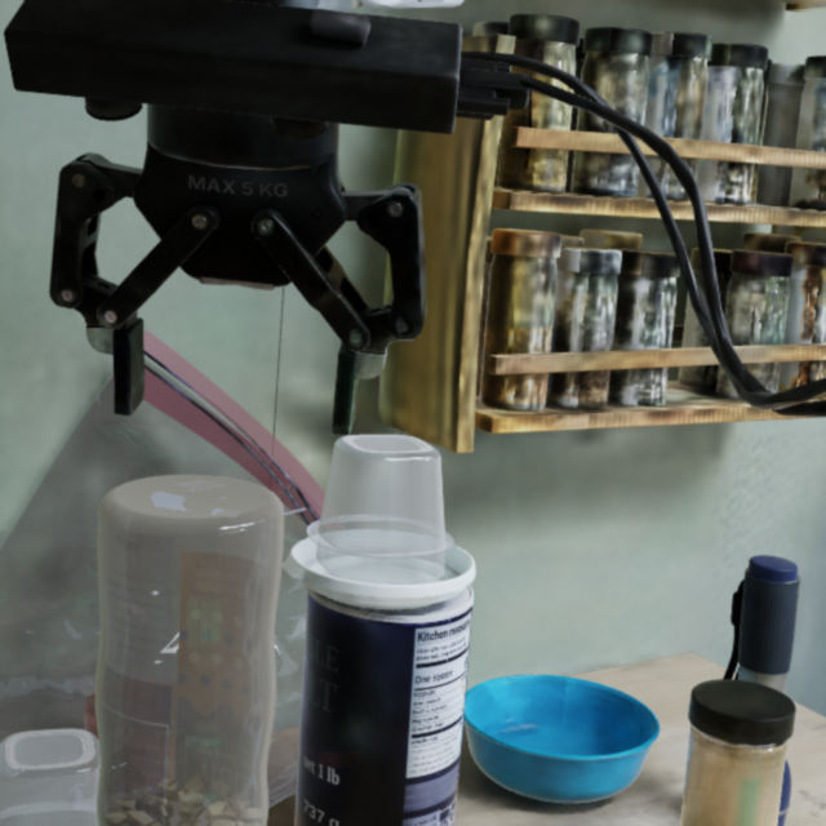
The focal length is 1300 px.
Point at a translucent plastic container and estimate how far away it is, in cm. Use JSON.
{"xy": [400, 473], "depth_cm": 62.6}
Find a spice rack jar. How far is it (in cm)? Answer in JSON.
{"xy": [519, 285], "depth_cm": 75.1}
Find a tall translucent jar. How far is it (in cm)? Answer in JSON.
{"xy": [160, 661], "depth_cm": 54.2}
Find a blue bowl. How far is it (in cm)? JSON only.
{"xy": [536, 720], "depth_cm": 81.4}
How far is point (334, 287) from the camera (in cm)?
51.2
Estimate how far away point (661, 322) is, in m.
0.806
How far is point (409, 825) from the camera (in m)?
0.644
